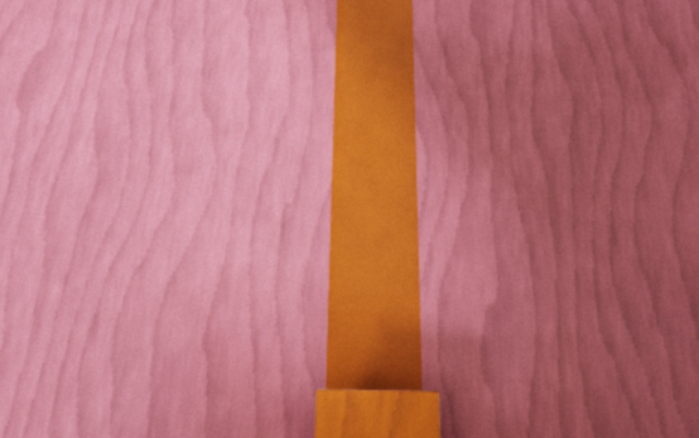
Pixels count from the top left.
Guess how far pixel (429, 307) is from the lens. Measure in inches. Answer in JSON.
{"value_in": 5}
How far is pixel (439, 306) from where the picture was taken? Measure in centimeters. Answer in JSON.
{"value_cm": 13}
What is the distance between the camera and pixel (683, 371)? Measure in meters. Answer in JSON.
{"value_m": 0.12}
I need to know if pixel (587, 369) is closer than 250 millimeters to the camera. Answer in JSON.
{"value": true}
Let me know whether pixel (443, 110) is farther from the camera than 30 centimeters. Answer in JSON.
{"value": false}
